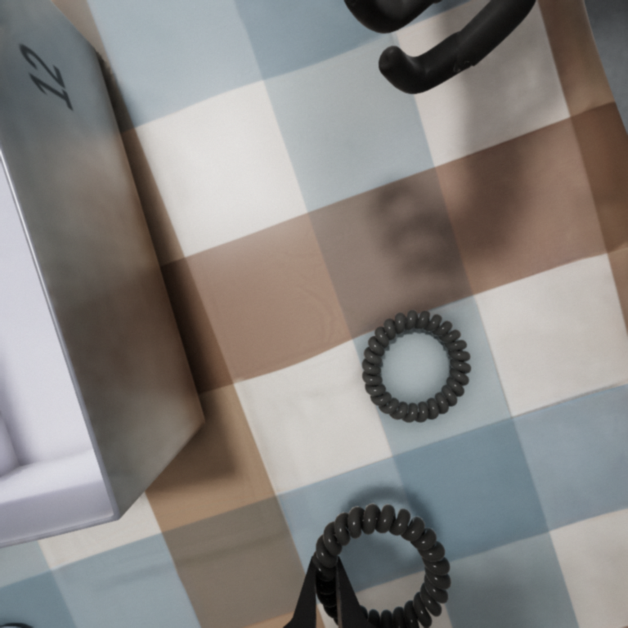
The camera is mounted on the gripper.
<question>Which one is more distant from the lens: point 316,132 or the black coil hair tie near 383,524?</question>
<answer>point 316,132</answer>
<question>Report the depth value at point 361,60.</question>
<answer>13.7 cm</answer>
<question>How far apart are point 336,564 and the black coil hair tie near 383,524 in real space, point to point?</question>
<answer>2.4 cm</answer>
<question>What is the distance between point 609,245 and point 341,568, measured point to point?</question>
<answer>18.5 cm</answer>
